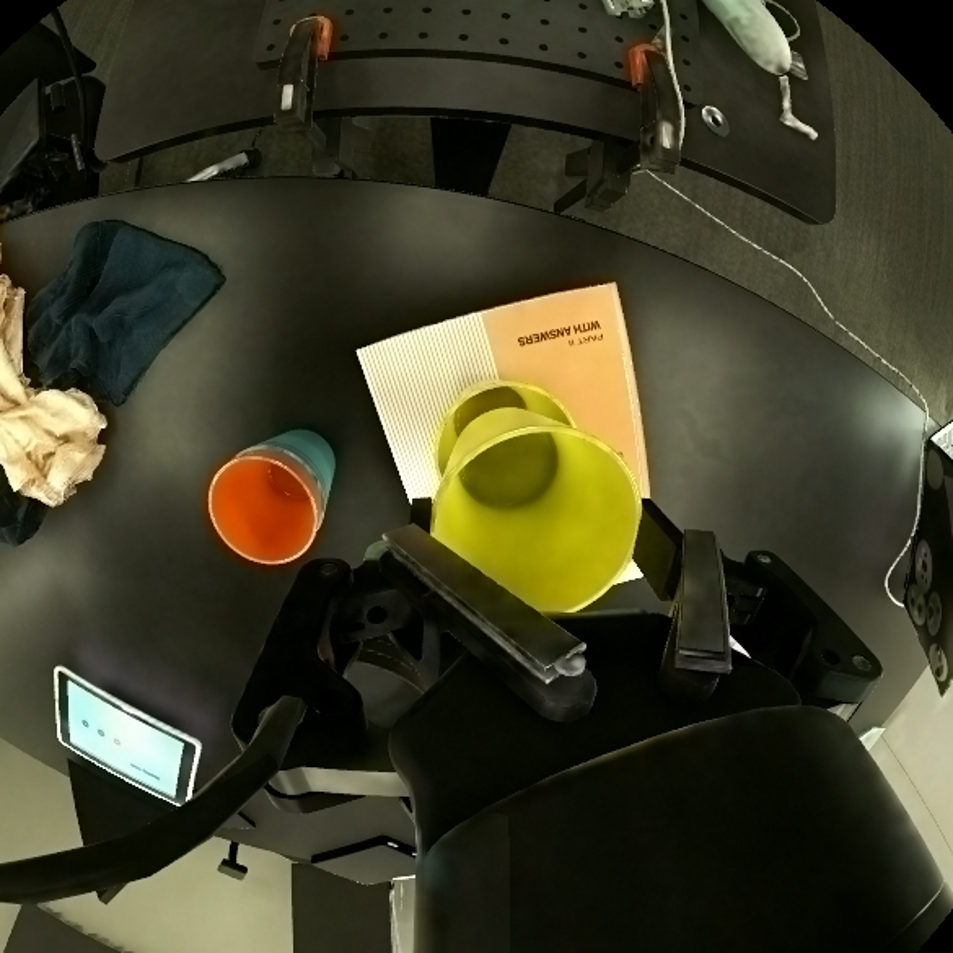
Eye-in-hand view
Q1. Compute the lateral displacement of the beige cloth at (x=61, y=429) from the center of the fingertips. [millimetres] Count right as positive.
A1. -379

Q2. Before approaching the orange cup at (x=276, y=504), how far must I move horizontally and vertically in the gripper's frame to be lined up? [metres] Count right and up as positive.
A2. [-0.167, -0.065]

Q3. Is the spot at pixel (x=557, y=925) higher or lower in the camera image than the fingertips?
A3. Lower.

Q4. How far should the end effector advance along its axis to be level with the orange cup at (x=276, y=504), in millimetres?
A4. 156

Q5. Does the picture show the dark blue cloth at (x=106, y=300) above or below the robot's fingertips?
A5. Above.

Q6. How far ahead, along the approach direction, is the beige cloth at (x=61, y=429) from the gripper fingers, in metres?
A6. 0.143

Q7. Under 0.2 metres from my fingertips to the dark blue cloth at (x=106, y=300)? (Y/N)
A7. N.

